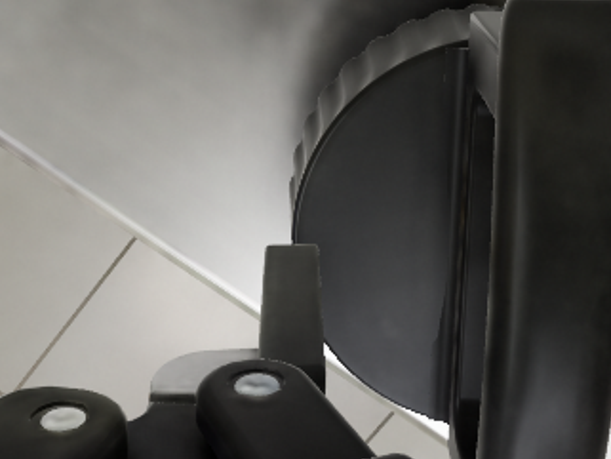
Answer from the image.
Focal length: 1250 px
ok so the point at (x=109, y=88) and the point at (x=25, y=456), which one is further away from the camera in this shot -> That would be the point at (x=109, y=88).
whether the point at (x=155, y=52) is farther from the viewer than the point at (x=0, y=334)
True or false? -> false
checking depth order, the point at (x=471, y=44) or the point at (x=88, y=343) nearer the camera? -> The point at (x=471, y=44).
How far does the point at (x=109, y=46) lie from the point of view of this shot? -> Roughly 20.9 cm from the viewpoint.
